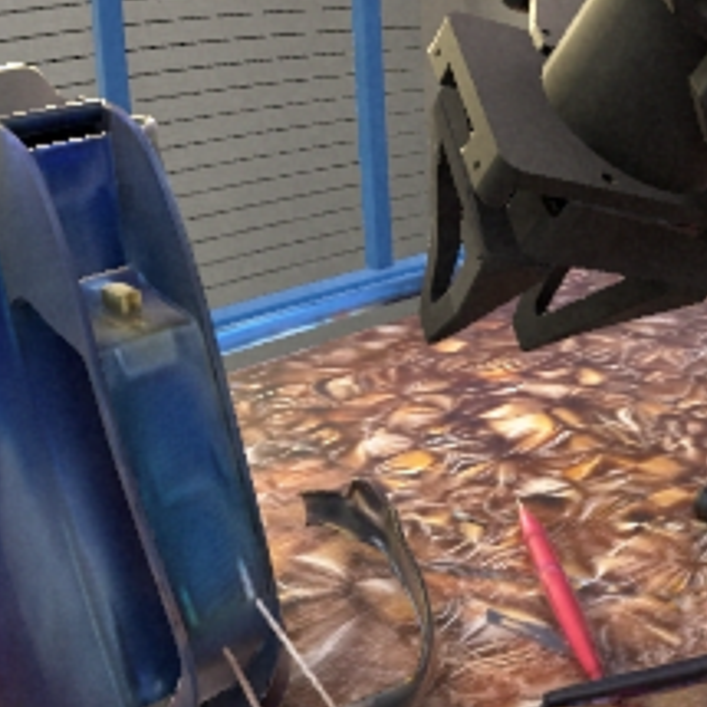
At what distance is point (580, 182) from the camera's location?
19.8cm

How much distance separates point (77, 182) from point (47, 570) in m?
0.113

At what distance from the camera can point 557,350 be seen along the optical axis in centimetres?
65.2

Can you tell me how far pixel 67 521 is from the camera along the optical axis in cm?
24.5

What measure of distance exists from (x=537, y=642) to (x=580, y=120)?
0.227 meters

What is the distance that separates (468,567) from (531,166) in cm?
25.3

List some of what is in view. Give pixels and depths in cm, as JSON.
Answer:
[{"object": "red test probe", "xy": [534, 544], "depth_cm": 39.4}, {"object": "dark blue kettle", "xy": [47, 491], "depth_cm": 24.2}, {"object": "black test probe", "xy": [573, 695], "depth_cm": 29.5}]

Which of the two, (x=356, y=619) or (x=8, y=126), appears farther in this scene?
(x=356, y=619)

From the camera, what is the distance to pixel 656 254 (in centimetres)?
22.8

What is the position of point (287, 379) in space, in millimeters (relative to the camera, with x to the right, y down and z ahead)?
(-48, 19, 639)

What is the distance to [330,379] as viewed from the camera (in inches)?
24.89

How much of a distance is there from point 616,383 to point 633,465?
4.72 inches

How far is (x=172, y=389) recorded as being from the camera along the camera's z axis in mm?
203

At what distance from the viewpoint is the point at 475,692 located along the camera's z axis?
1.055 feet

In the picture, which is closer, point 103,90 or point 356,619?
point 356,619

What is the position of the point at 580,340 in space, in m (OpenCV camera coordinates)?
(0.177, -0.011, 0.668)

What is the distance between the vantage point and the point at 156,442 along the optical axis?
0.201m
